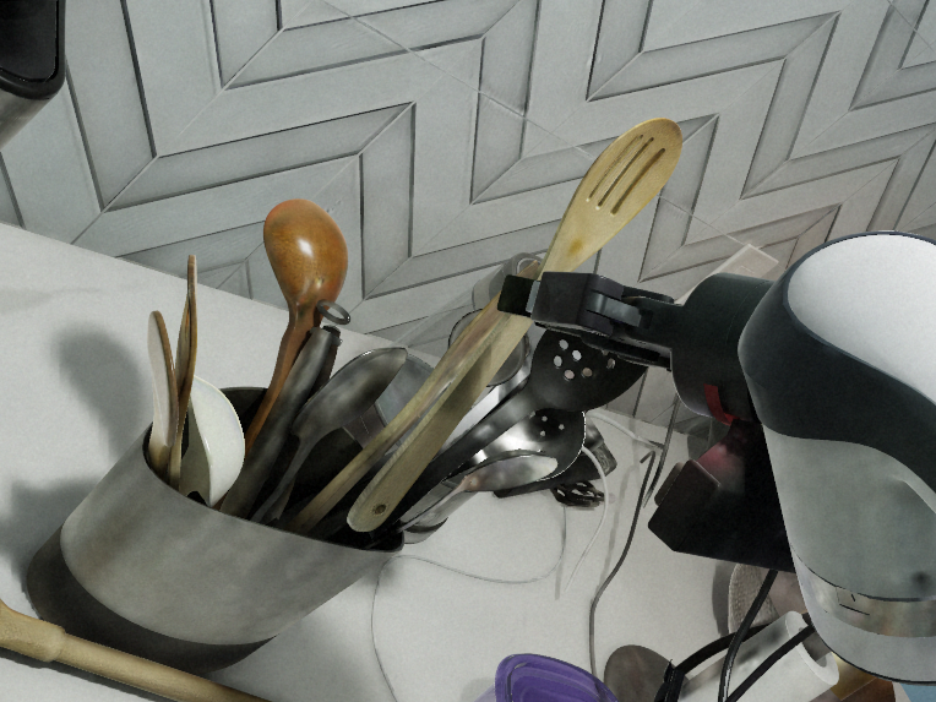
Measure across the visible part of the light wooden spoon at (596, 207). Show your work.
Actual size ~ 11.7 cm
Edge pixels: (534, 274), (676, 123)
Size in the image = sqrt((676 - 534)**2 + (274 - 123)**2) = 207 px
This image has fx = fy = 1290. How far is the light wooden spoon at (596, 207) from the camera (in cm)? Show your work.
Depth = focal length * actual size / size in the image = 1290 * 11.7 / 207 = 72.9 cm
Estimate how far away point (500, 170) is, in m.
1.196
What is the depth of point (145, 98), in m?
0.954
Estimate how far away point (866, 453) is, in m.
0.430
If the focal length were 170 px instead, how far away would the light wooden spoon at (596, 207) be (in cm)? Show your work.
Depth = focal length * actual size / size in the image = 170 * 11.7 / 207 = 9.6 cm
